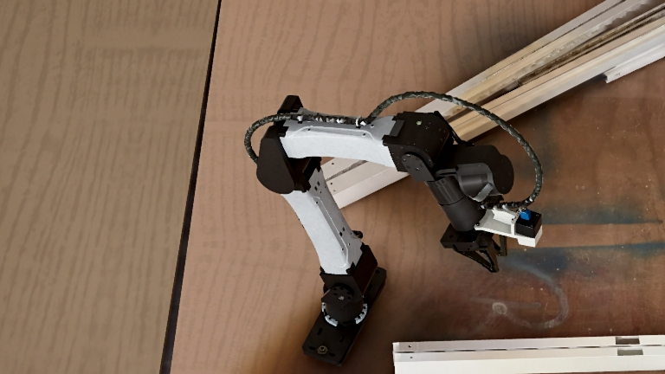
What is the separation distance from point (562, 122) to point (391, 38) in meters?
0.376

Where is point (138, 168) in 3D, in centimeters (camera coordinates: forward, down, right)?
(341.4, -3.3, -34.3)

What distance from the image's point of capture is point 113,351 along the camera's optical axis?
316.1 cm

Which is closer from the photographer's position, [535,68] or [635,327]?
[635,327]

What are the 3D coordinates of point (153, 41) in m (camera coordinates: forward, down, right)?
(3.614, -0.272, -0.336)

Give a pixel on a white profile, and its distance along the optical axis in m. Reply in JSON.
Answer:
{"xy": [612, 341], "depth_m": 3.047}

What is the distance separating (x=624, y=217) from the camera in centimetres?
325.9

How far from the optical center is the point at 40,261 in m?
3.296

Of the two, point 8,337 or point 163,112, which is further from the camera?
point 163,112

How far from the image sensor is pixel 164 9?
144.38 inches

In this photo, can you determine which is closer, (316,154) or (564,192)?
(316,154)

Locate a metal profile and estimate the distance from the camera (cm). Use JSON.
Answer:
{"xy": [623, 70], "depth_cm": 345.5}

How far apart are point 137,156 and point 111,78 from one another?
20.4 centimetres

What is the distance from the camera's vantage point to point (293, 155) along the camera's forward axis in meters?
2.827

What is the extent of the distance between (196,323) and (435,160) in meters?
0.653

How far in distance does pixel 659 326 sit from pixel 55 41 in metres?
1.277

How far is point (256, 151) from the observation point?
3419 millimetres

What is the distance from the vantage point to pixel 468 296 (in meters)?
3.178

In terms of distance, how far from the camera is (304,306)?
3.191m
